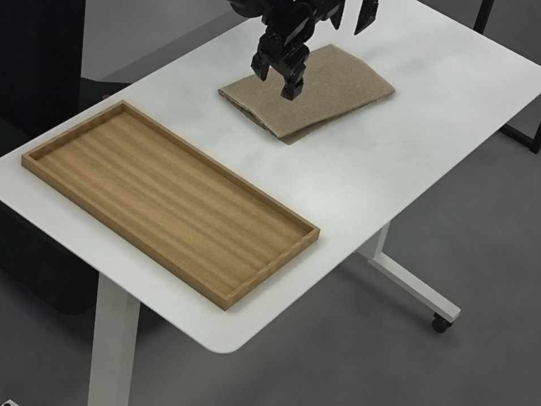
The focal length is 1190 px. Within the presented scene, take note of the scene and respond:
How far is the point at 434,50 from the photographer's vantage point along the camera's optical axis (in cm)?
267.9

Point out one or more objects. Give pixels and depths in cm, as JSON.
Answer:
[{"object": "wooden tray wall", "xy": [246, 185], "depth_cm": 219.3}]

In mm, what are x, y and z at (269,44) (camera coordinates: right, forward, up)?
(-1, 2075, 276)

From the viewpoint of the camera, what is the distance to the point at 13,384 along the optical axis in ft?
9.123

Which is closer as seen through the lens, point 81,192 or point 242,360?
point 81,192

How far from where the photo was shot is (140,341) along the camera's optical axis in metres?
2.943

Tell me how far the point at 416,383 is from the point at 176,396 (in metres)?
0.611

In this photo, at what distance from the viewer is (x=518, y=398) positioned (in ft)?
9.890

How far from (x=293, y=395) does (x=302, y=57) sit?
104.5 centimetres

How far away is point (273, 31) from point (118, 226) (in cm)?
42.7

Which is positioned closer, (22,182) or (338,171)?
(22,182)

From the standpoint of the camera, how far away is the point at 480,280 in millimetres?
3319

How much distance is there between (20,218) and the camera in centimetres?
274.5

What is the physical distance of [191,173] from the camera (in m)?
2.215

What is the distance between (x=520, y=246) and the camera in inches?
136.08

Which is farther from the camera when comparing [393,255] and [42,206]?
[393,255]

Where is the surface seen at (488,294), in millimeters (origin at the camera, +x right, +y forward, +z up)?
(602, 3283, -251)

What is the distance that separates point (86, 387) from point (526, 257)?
134.8cm
